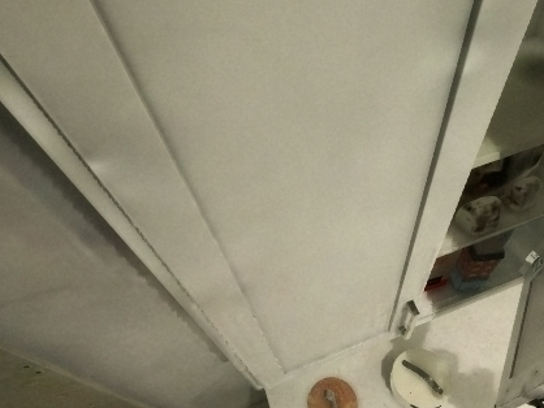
[INFO] the spot at column 13, row 276 vs the brown round trivet at column 318, row 400 farther: The brown round trivet at column 318, row 400.
[INFO] the spot at column 210, row 189 vs the cream lid at column 427, row 383 farther: The cream lid at column 427, row 383.
[INFO] the spot at column 454, row 239 vs the spot at column 130, row 273 farther: The spot at column 130, row 273.
[INFO] the spot at column 182, row 311 vs the spot at column 3, row 109 farther: The spot at column 182, row 311.
[INFO] dist the spot at column 182, row 311 to the cream lid at column 427, row 383: 0.855 m.
[INFO] depth reading for the spot at column 212, row 20: 0.236 m.
